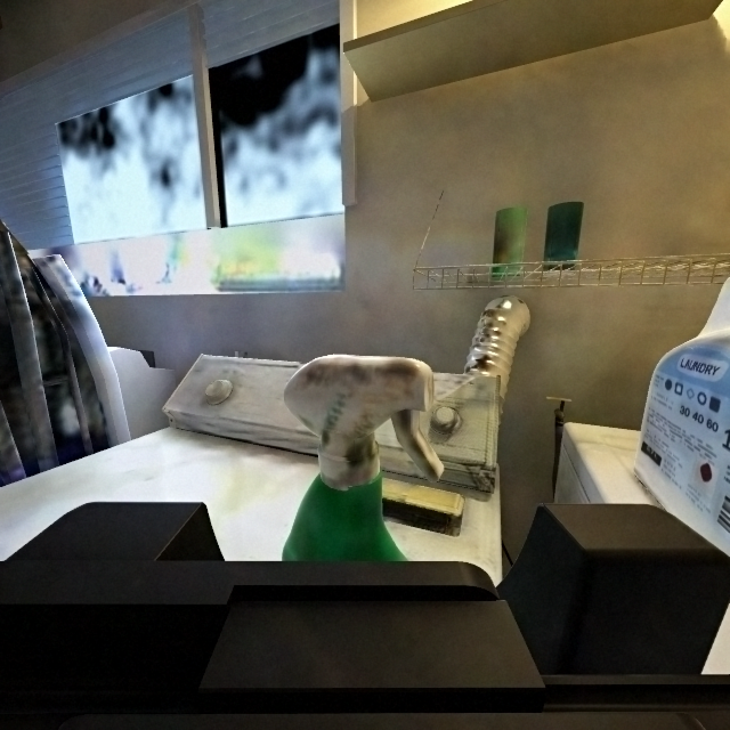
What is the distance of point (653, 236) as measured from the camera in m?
0.676

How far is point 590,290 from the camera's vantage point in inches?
28.85

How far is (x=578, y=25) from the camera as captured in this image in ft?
1.985

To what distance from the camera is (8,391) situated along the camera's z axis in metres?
0.745

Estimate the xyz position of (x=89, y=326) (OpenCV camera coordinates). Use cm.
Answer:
(-71.2, -9.9, 80.1)

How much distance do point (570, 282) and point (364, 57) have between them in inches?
27.22

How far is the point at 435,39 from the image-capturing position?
636 mm

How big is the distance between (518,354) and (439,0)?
873mm

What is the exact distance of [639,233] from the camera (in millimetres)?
683

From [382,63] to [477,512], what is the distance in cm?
93.4

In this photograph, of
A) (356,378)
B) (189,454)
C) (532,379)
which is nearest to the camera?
(356,378)

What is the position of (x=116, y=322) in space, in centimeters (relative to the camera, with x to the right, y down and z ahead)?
(-109.6, -18.9, 136.9)

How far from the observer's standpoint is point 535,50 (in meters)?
0.664

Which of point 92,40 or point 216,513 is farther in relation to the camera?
point 92,40

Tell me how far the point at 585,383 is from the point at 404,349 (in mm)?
466

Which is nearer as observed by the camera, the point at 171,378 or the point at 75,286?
the point at 75,286

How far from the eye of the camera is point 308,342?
1.035m
